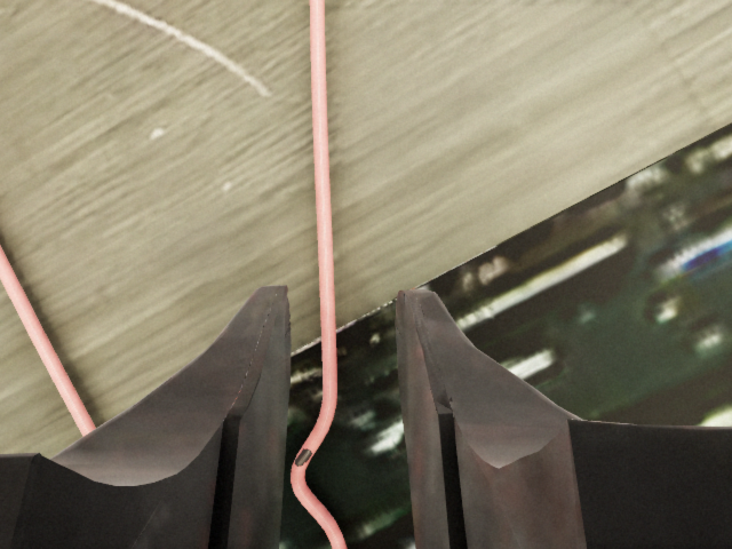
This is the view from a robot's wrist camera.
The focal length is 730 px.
The depth of the pink hanger near column 328, row 268 is 18.2 cm.
Along the camera's viewing axis, pixel column 429, row 508 is 9.8 cm out.
The Euclidean distance from the pink hanger near column 328, row 268 to pixel column 386, row 406 measures 3.8 cm.
